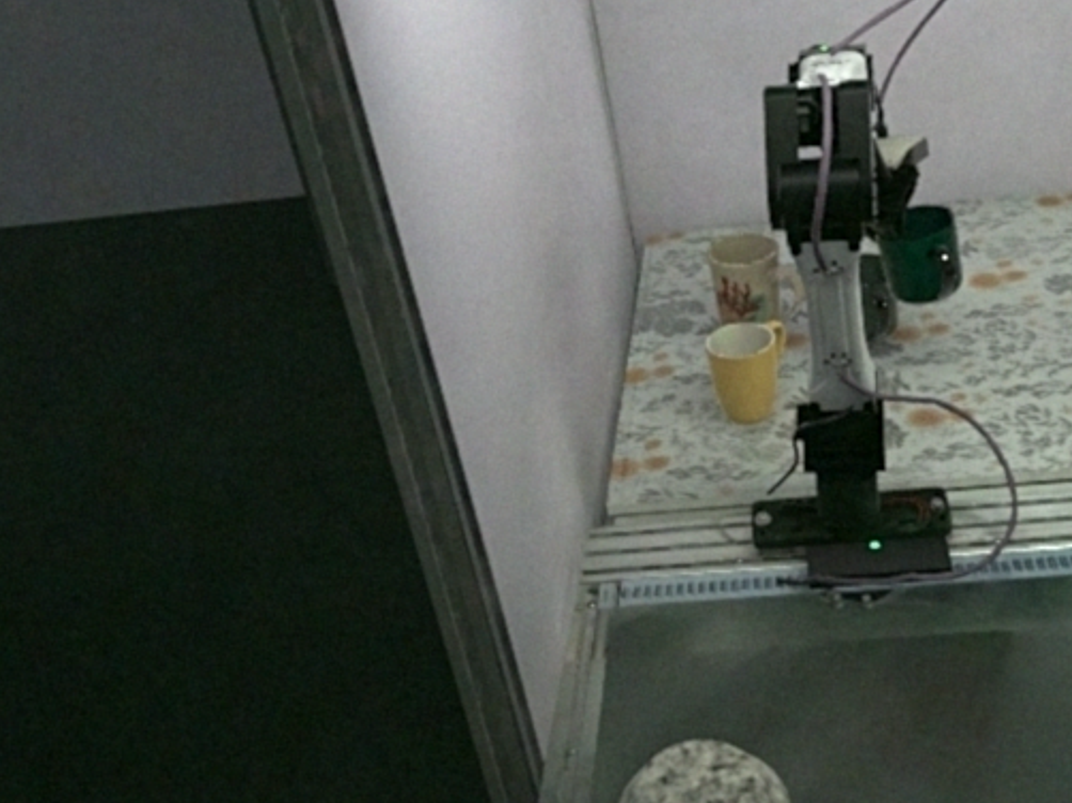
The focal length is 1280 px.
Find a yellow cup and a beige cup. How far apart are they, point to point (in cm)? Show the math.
Yellow cup: pixel (739, 374), depth ≈ 147.7 cm
Beige cup: pixel (735, 259), depth ≈ 167.1 cm
Difference in the image plane ≈ 14.9 cm
Depth difference = 167.1 − 147.7 = 19.4 cm
Total distance = √(difference in the image plane² + depth difference²) = √(14.9² + 19.4²) = 24.5 cm
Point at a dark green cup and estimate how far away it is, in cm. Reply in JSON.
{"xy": [932, 280], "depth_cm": 142.1}
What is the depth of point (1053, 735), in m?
1.07
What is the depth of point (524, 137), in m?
1.27
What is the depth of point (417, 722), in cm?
224.1
